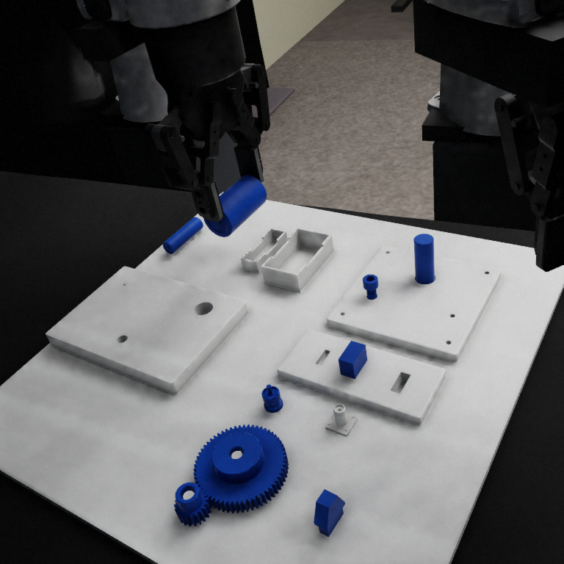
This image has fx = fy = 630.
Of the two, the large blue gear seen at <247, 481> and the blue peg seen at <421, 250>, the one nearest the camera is the large blue gear.
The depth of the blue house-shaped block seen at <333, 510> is 371 mm.
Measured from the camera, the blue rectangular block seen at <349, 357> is 458 mm away.
